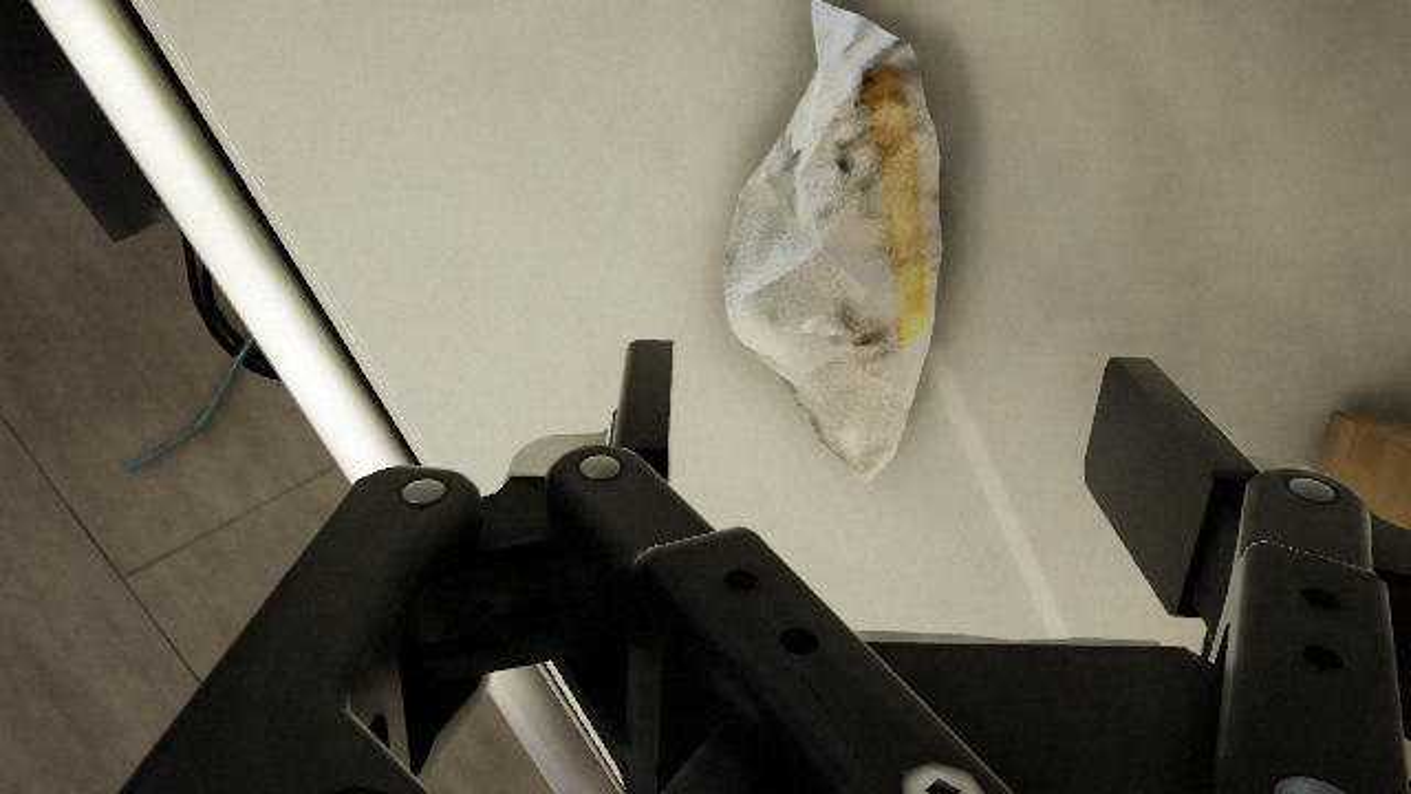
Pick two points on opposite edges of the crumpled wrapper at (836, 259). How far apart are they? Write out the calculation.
Actual size ≈ 7.6 cm
Opposite edges: (800, 406), (893, 35)
Apparent size = sqrt((893 - 800)^2 + (406 - 35)^2) = 382 px
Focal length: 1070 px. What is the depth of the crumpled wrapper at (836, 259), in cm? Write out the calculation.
Distance = focal length * actual size / apparent size = 1070 * 7.6 / 382 = 21.3 cm
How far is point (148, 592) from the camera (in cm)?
118.1
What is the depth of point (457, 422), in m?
0.228
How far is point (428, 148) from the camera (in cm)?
21.1
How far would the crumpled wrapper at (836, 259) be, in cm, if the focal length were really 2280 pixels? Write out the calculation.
Distance = focal length * actual size / apparent size = 2280 * 7.6 / 382 = 45.4 cm
